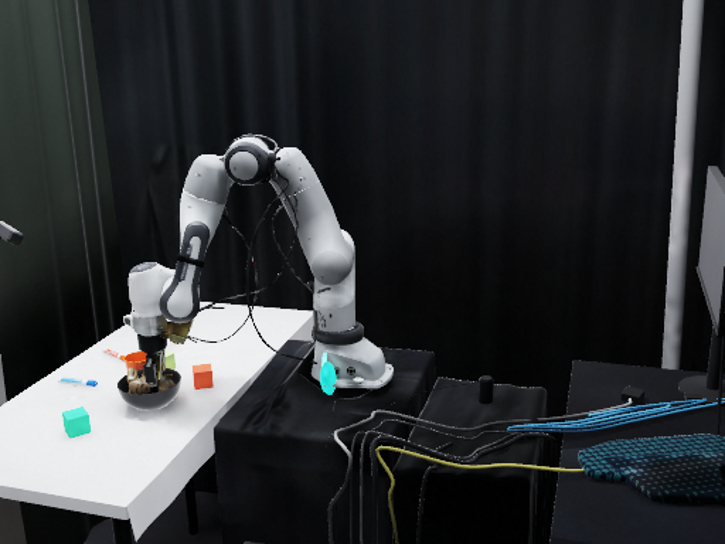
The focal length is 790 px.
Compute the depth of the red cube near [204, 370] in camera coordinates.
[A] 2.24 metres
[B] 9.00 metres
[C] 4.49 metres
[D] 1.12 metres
[A]
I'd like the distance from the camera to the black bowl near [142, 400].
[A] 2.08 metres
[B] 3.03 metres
[A]
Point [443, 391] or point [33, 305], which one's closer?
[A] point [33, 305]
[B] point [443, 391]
[B]
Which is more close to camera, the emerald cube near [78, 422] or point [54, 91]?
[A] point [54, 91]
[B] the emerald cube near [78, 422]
[B]
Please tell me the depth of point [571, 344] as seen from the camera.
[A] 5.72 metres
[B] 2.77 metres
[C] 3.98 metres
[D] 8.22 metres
[B]
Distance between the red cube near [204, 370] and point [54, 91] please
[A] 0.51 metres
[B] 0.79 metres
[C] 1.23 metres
[C]
